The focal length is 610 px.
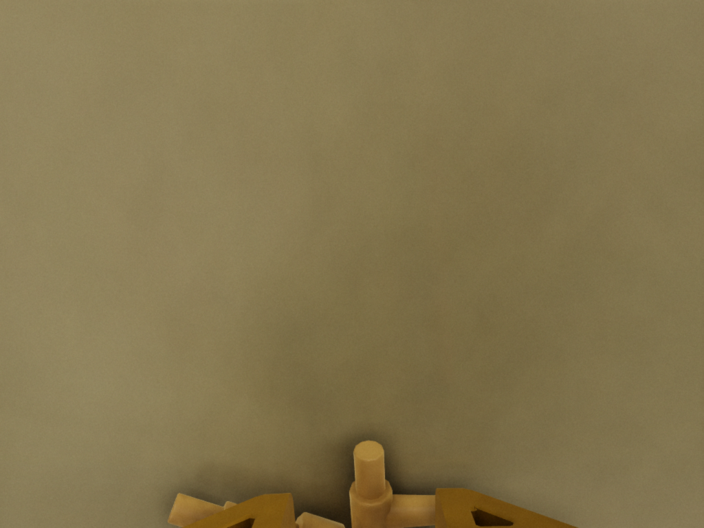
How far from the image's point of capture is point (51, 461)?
0.10m

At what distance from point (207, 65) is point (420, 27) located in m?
0.03

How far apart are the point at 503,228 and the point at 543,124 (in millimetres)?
15

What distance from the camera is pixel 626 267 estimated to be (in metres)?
0.09

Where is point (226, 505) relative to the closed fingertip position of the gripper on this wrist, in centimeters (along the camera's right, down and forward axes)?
(-2.3, 0.2, 0.8)

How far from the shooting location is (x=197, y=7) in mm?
76

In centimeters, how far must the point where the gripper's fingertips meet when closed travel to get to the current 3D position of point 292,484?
1.9

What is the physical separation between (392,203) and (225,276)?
2.7 cm

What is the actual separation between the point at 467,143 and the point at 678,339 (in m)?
0.05

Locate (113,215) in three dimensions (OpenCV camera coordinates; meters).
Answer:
(-0.034, -0.007, 0.087)

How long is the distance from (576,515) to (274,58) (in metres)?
0.09

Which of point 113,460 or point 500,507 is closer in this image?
point 500,507

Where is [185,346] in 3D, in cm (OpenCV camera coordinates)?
(-2.6, 1.3, 9.5)

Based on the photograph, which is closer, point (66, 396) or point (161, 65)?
point (161, 65)

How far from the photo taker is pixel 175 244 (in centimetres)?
8.8

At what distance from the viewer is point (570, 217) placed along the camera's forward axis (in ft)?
0.28

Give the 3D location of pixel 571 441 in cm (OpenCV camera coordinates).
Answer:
(3.7, 3.0, 10.2)

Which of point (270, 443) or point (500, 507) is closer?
point (500, 507)

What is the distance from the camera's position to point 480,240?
88 mm

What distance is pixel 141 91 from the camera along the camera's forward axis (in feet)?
0.26

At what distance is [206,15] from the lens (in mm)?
76

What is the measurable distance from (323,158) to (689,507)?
8.9 cm

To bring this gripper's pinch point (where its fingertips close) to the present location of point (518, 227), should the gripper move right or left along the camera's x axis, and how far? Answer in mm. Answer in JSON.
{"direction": "right", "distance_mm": 22}

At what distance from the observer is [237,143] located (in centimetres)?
8.2
